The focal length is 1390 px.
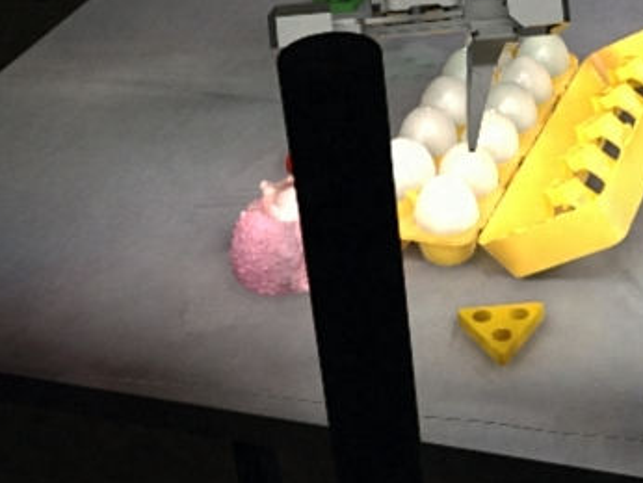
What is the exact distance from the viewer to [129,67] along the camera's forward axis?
3.909ft

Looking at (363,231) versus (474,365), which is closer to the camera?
(363,231)

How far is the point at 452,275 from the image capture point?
88.7 centimetres

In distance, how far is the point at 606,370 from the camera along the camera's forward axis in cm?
79.3

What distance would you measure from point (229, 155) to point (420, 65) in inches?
7.52

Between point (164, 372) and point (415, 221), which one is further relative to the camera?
point (415, 221)

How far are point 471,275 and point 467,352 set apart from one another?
0.252 feet

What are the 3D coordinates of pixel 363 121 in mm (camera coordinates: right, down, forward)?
(9, -27, 309)

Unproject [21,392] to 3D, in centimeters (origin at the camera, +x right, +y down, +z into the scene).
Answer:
(-18.1, 9.1, 86.3)

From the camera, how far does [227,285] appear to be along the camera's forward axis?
907 millimetres

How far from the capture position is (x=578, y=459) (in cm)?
73.6

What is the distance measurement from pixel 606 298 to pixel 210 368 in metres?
0.24

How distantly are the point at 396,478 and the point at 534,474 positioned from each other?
1.299ft

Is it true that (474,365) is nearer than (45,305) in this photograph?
Yes

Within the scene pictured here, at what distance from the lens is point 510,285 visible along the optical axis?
872 mm

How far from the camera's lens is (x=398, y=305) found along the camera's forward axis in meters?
0.34

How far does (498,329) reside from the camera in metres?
0.82
